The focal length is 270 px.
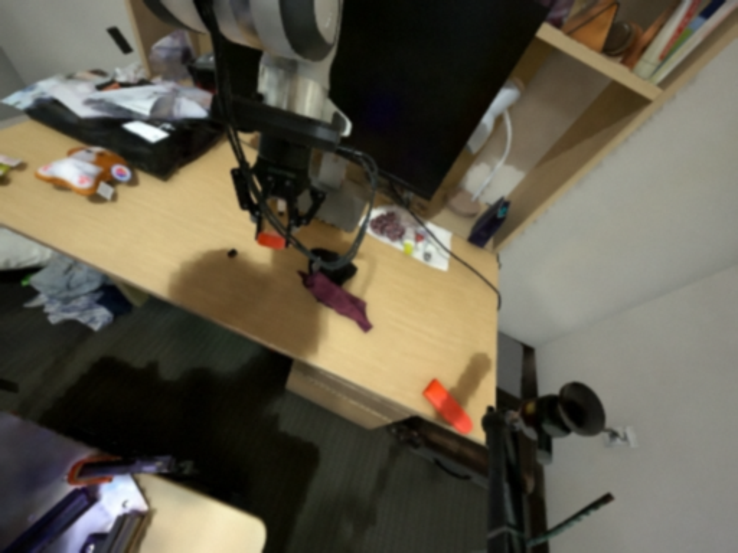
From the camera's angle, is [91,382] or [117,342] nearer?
[91,382]

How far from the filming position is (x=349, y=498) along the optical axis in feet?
3.382

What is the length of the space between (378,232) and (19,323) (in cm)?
139.7

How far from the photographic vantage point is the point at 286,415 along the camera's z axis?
111.6 centimetres

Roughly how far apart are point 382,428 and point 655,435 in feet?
3.144

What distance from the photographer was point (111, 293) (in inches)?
43.98

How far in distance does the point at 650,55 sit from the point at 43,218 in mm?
1154

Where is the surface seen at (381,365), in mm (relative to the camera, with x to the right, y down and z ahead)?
(25, 183, 557)

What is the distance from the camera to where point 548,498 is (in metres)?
1.141

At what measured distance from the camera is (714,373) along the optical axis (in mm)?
844

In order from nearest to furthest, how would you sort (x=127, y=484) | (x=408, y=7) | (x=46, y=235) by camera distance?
1. (x=127, y=484)
2. (x=408, y=7)
3. (x=46, y=235)

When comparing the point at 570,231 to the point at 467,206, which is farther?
the point at 570,231

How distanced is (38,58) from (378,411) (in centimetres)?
205.5

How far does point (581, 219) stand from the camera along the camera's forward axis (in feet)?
3.149

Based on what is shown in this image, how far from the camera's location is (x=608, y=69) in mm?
503

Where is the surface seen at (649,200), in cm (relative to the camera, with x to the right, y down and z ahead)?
(88.3, -23.8, 85.2)

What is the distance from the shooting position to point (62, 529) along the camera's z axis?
0.304 meters
